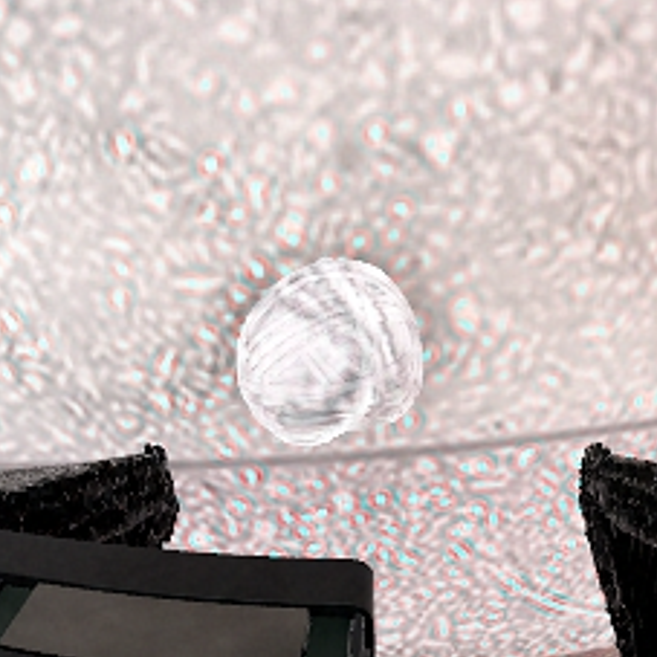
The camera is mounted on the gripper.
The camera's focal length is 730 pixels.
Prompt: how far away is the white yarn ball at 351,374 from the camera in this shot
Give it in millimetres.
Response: 258

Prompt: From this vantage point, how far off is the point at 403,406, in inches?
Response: 11

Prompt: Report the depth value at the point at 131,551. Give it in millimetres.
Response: 78

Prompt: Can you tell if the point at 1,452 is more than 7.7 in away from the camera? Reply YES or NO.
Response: YES.

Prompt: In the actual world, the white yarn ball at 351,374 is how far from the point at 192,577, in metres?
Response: 0.19

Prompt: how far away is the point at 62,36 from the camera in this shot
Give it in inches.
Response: 11

